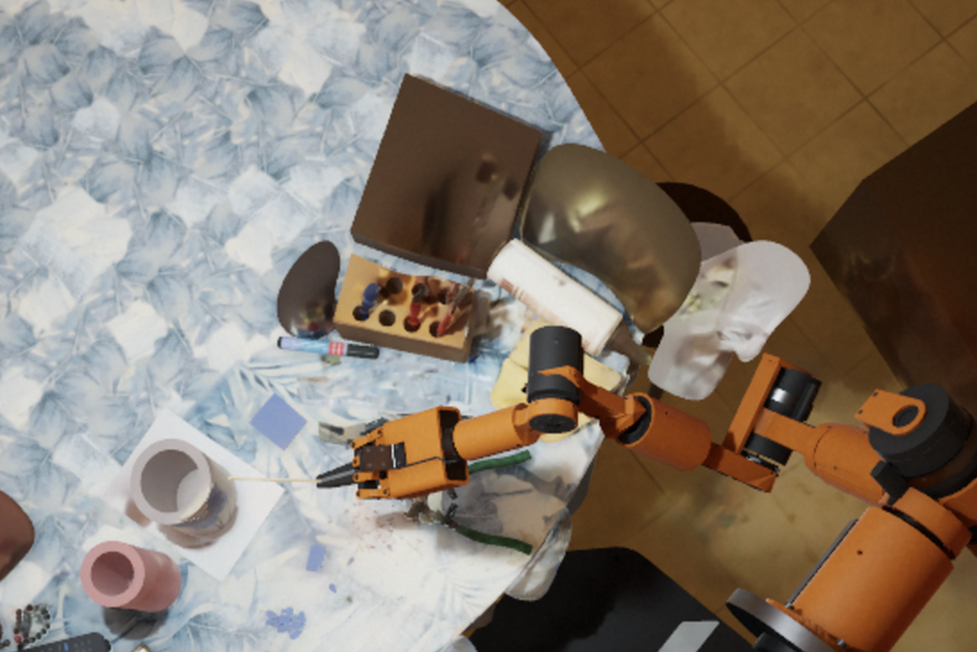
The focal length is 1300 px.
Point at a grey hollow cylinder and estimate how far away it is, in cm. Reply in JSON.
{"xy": [197, 482], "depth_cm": 175.2}
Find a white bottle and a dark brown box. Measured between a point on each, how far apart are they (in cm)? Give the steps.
White bottle: pixel (509, 273), depth ≈ 173.2 cm
Dark brown box: pixel (453, 151), depth ≈ 177.2 cm
Difference in the image plane ≈ 18.4 cm
Depth difference = 177.2 - 173.2 = 4.0 cm
Total distance = √(difference in the image plane² + depth difference²) = √(18.4² + 4.0²) = 18.8 cm
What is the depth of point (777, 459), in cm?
143.4
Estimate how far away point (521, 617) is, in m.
2.024
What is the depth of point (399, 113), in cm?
178.9
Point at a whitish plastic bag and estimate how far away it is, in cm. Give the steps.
Pixel: (756, 287)
Edge pixels: (709, 393), (754, 242)
Size in the image = √((754 - 709)² + (393 - 242)²) = 158 px
Real size ≈ 24.0 cm
Distance from the camera = focal length × real size / size in the image = 1300 × 24.0 / 158 = 197.5 cm
